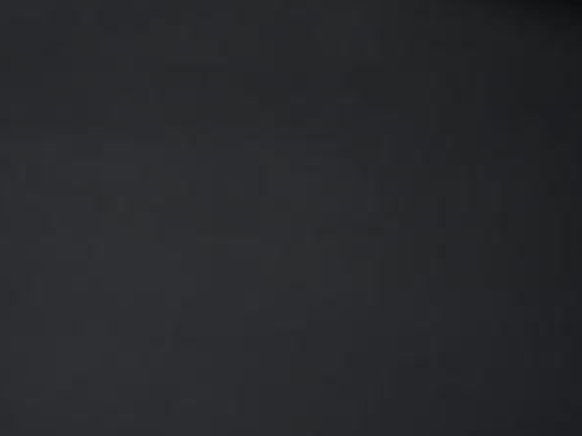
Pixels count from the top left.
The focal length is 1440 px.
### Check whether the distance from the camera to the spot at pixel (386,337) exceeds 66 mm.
Yes

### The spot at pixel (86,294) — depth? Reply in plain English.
The spot at pixel (86,294) sits 152 mm from the camera.

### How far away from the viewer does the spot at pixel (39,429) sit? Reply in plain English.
In camera coordinates, the spot at pixel (39,429) has a depth of 158 mm.

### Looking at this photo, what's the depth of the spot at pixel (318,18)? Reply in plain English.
The image puts the spot at pixel (318,18) at a depth of 142 mm.

